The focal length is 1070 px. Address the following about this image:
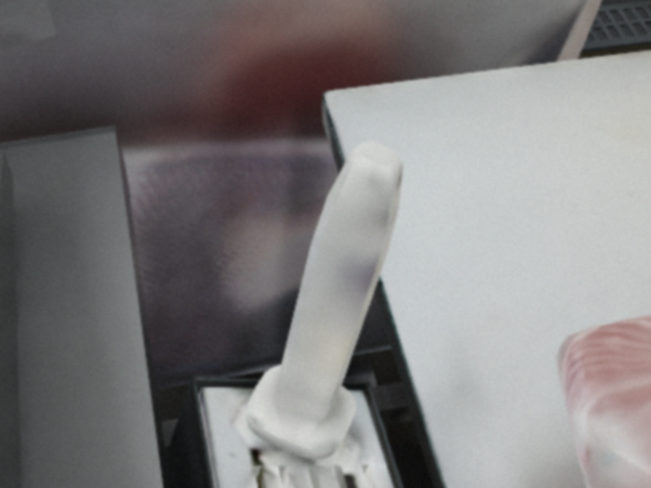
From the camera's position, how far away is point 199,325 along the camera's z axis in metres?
0.799

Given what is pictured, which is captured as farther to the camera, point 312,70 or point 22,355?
point 312,70

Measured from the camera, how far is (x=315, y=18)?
1.999 feet

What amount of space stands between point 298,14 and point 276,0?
0.016 meters

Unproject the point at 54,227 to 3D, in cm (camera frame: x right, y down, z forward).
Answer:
(-11.8, -0.7, 47.4)

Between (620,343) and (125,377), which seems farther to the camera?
(125,377)

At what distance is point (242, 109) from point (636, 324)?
1.270 feet

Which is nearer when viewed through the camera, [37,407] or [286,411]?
[286,411]

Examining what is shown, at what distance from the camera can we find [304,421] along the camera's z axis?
37.5 cm

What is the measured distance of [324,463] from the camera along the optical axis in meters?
0.383

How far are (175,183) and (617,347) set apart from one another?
437mm

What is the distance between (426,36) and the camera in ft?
2.082

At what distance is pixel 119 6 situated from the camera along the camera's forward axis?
0.580 meters

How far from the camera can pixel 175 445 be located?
1.344ft

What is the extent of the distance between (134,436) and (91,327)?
6.0 centimetres

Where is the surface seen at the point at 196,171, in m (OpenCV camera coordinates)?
(-0.082, -0.046, 0.688)

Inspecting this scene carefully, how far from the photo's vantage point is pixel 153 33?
1.955ft
